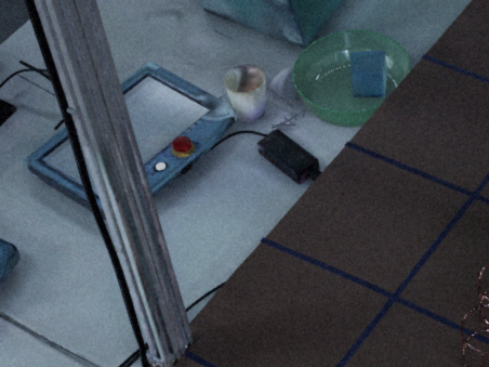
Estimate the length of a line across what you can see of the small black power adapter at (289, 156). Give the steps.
True span ≈ 5.4 cm
Opposite edges: (280, 169), (299, 145)
Span in the image = √((299 - 280)² + (169 - 145)²) = 31 px
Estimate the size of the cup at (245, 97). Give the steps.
True span ≈ 9.6 cm
Opposite edges: (245, 64), (245, 120)
Span in the image = 120 - 64 = 56 px
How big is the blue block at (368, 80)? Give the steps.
True span ≈ 8.0 cm
Opposite edges: (368, 51), (368, 97)
Span in the image = 97 - 51 = 46 px
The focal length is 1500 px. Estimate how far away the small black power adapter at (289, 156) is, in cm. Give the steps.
Depth = focal length × true span / span in the image = 1500 × 5.4 / 31 = 261.3 cm
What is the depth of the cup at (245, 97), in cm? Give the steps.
Depth = focal length × true span / span in the image = 1500 × 9.6 / 56 = 257.1 cm
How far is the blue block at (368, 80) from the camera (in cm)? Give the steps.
Depth = focal length × true span / span in the image = 1500 × 8.0 / 46 = 260.9 cm
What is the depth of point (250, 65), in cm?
259.3
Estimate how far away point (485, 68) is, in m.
2.554
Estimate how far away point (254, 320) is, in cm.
224.5
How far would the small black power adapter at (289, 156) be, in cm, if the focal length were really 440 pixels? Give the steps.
Depth = focal length × true span / span in the image = 440 × 5.4 / 31 = 76.6 cm
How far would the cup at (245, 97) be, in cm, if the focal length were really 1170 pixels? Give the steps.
Depth = focal length × true span / span in the image = 1170 × 9.6 / 56 = 200.6 cm
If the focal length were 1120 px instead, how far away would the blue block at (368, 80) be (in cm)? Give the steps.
Depth = focal length × true span / span in the image = 1120 × 8.0 / 46 = 194.8 cm
